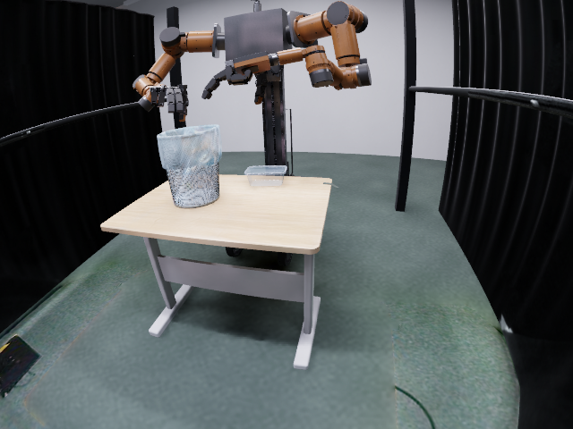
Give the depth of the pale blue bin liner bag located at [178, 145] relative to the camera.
~87.0 cm.
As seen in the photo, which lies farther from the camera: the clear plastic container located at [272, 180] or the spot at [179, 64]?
The spot at [179, 64].
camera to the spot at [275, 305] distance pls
~138.1 cm.
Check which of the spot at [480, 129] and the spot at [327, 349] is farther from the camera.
The spot at [480, 129].
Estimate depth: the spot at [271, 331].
~122.2 cm.
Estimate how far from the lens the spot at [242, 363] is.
~105.5 cm.
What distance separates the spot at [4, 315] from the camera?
~96.5 cm.
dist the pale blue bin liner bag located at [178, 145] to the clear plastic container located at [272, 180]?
~42.8 cm.
